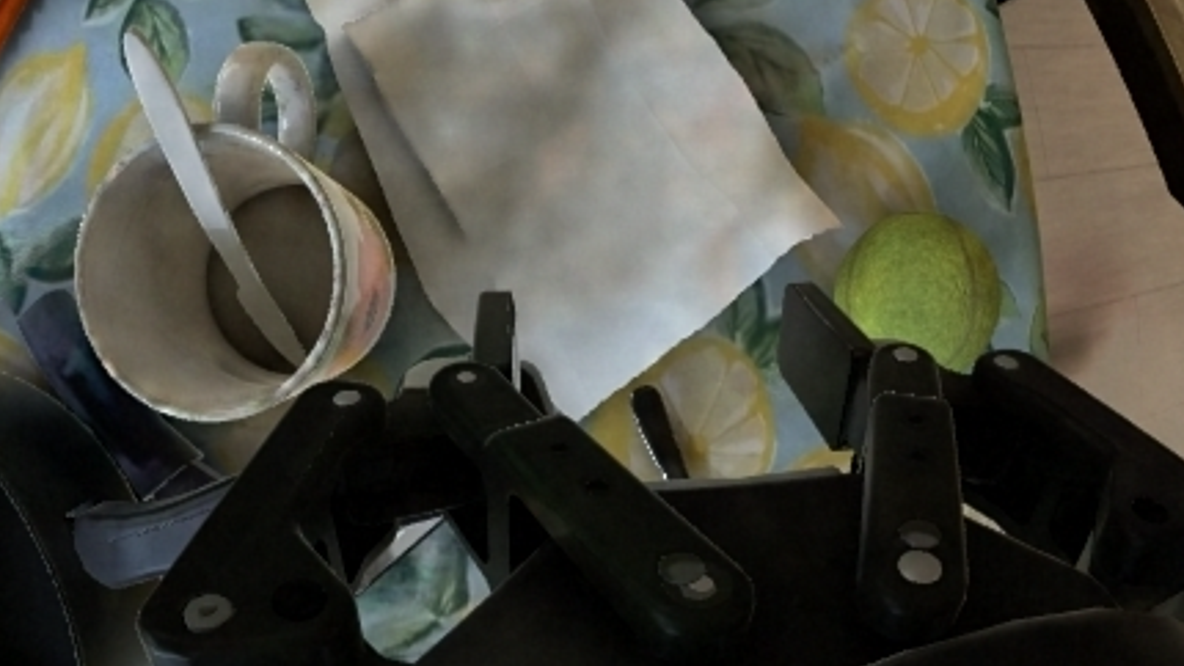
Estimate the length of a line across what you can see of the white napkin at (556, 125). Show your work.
Real size ≈ 14.3 cm
Endpoints: (402, 239), (698, 22)
Size in the image = √((698 - 402)² + (239 - 22)²) = 367 px
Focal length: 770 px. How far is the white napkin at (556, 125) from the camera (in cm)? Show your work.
Depth = focal length × real size / size in the image = 770 × 14.3 / 367 = 30.0 cm
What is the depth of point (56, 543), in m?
0.210
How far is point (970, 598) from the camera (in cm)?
6.8
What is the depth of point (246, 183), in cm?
27.6
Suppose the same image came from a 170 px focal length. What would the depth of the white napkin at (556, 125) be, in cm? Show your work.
Depth = focal length × real size / size in the image = 170 × 14.3 / 367 = 6.6 cm
